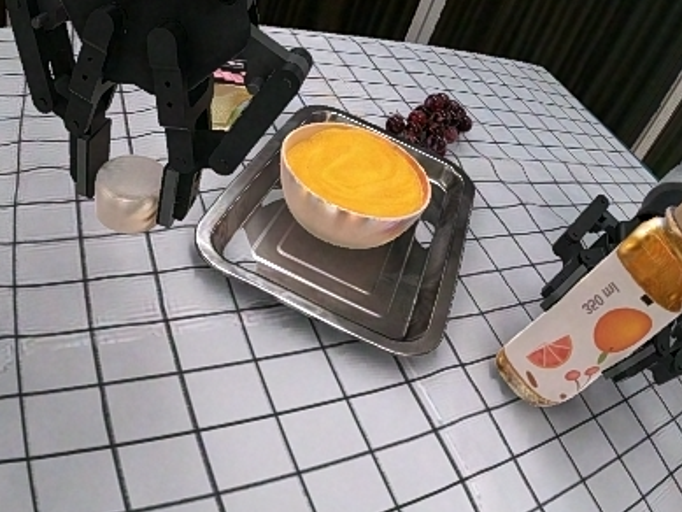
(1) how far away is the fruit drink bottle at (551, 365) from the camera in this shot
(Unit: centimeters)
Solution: 33.7
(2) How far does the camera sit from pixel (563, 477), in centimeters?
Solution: 32.9
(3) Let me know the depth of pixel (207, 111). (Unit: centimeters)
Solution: 22.6
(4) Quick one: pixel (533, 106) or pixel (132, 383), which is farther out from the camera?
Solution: pixel (533, 106)
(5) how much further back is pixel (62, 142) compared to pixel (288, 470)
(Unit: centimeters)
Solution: 11.7
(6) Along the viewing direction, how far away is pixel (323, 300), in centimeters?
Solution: 37.2
